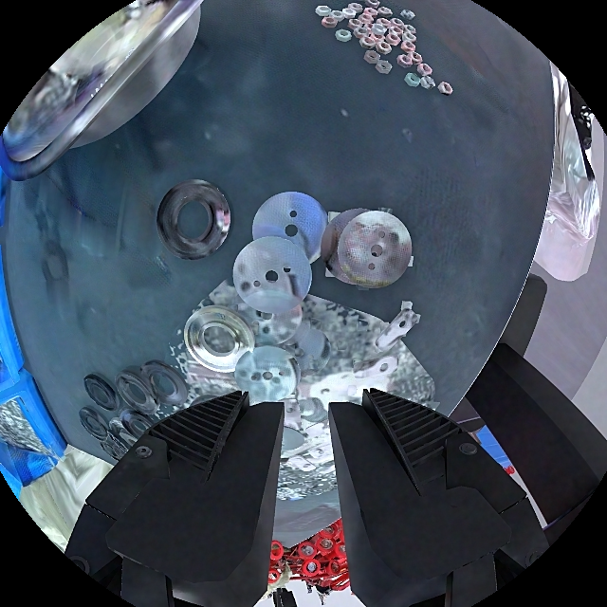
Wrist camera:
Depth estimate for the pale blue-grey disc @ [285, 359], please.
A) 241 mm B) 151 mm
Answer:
B)
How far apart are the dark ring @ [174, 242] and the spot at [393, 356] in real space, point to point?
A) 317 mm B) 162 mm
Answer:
B)
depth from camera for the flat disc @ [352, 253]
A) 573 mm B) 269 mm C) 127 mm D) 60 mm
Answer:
C)
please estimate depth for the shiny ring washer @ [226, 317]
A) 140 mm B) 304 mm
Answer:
A)
